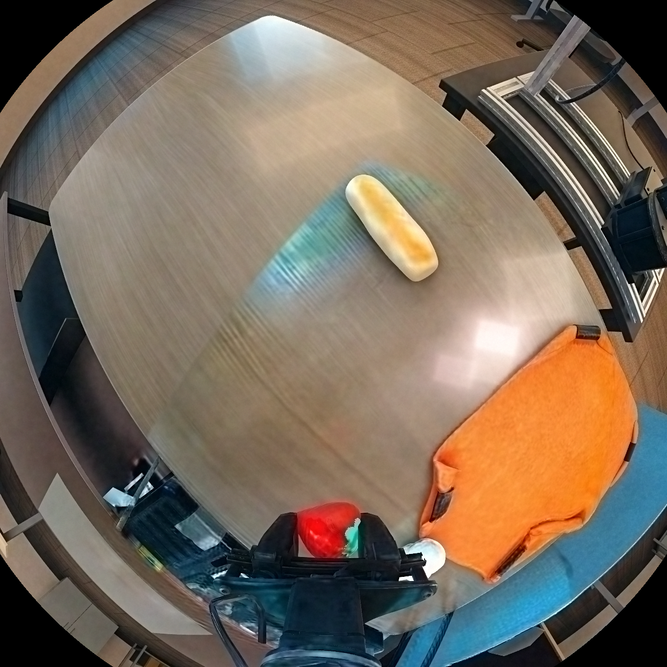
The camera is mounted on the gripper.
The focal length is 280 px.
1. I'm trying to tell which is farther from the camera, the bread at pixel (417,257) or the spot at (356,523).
the bread at pixel (417,257)
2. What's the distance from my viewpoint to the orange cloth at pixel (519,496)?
201 mm
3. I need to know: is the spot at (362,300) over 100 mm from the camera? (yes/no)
yes
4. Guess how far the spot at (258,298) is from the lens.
213 mm
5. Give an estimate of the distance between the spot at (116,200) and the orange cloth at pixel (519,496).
539 mm
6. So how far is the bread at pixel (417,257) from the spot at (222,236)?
160 mm
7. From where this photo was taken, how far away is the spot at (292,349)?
212 mm
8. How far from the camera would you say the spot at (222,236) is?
213 mm
